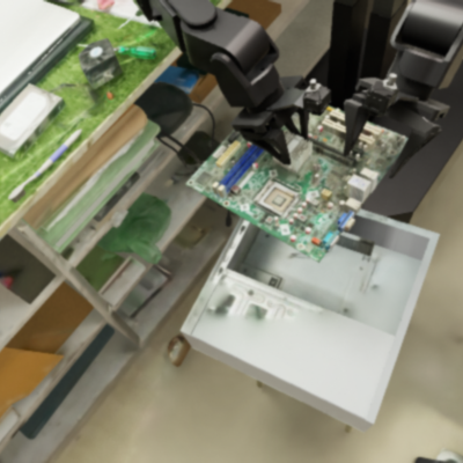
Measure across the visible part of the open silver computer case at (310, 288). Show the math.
True span ≈ 34.7 cm
Edge pixels: (225, 246), (405, 335)
Span in the image = √((405 − 225)² + (335 − 246)²) = 201 px
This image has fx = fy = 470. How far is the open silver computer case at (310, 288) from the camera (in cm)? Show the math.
Distance from the camera = focal length × true span / span in the image = 470 × 34.7 / 201 = 81.1 cm
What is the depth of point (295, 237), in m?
0.658
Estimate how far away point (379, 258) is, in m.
0.969
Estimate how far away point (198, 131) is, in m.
1.393
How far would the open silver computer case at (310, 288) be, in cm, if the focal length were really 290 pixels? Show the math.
Distance from the camera = focal length × true span / span in the image = 290 × 34.7 / 201 = 50.1 cm
